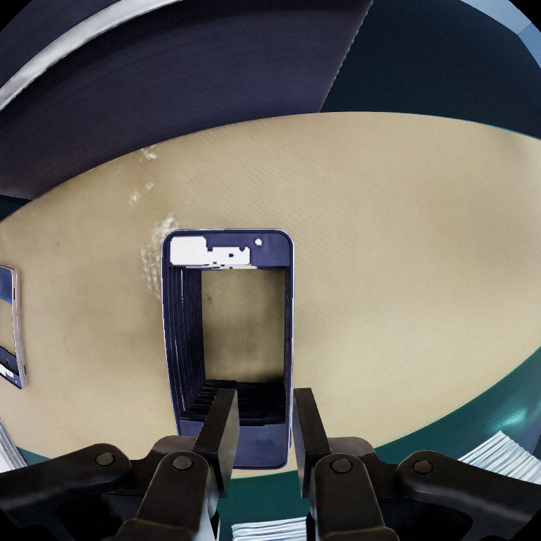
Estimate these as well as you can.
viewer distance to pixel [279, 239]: 14 cm
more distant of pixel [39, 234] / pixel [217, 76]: pixel [39, 234]
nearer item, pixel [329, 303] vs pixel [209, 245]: pixel [209, 245]
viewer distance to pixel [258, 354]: 21 cm
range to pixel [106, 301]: 20 cm
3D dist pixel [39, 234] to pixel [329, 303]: 33 cm
